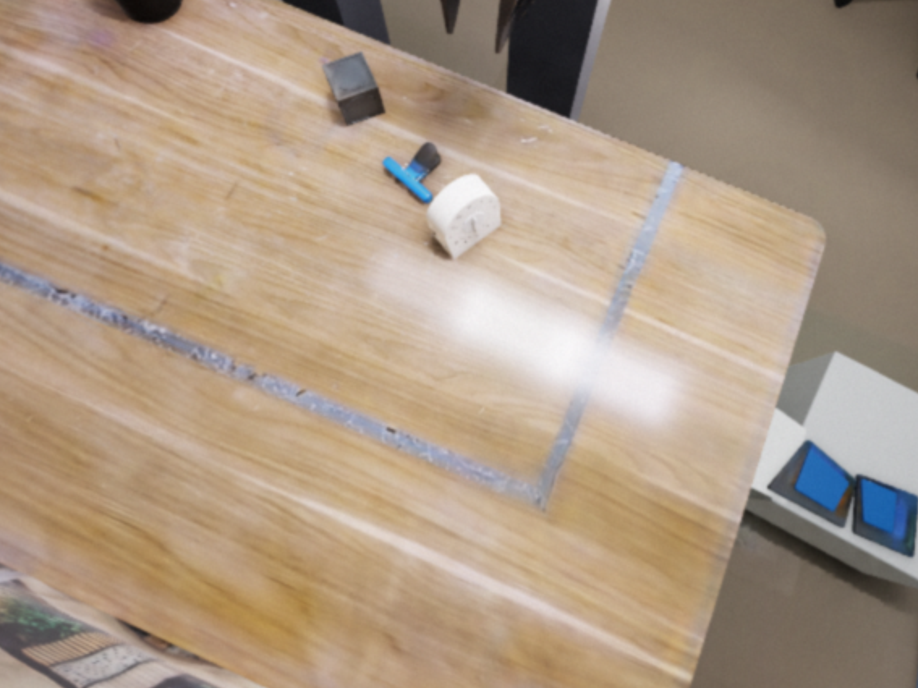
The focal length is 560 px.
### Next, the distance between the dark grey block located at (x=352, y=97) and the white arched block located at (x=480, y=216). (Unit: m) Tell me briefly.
Approximately 0.222 m.

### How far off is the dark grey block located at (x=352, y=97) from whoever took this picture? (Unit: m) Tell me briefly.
Looks like 0.692 m.

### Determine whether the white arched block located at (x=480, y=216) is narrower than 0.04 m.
No.

